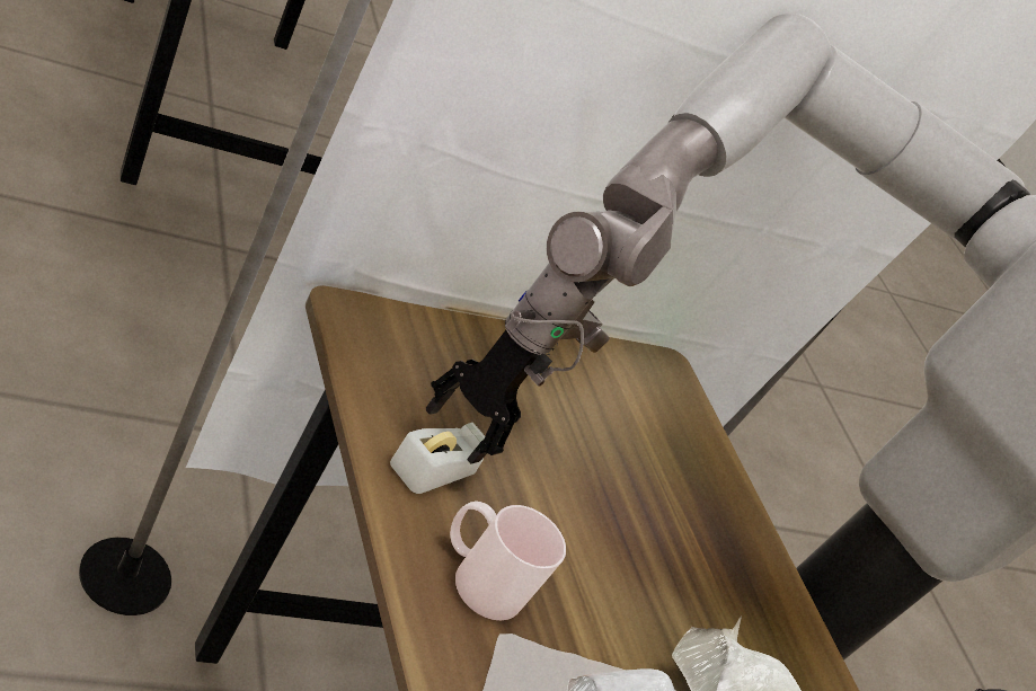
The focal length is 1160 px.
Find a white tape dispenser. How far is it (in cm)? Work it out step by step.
Pixel: (428, 448)
Edge pixels: (429, 428), (449, 483)
Span in pixels = √((449 - 429)² + (483 - 428)²) = 59 px
Physical span ≈ 6.8 cm
Distance from the camera = focal length × physical span / span in pixels = 1160 × 6.8 / 59 = 133.7 cm
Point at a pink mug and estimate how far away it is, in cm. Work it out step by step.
Pixel: (540, 548)
Edge pixels: (459, 595), (533, 509)
Span in pixels = √((533 - 459)² + (595 - 509)²) = 113 px
Physical span ≈ 11.8 cm
Distance from the camera = focal length × physical span / span in pixels = 1160 × 11.8 / 113 = 121.1 cm
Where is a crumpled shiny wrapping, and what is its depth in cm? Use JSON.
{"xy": [741, 682], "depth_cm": 114.2}
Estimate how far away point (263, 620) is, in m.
2.050
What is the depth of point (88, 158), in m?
2.726
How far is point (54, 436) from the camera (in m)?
2.140
